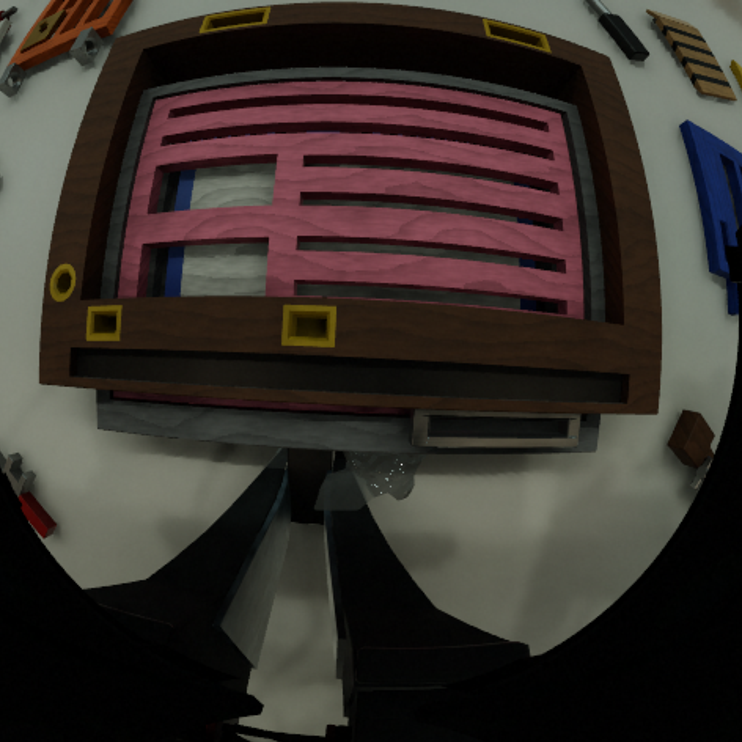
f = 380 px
from the fingertips, is the pink grate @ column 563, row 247 under 40 mm away
A: No
B: Yes
=> A: No
from the fingertips, is the door under 500 mm away
A: Yes
B: No
=> A: Yes
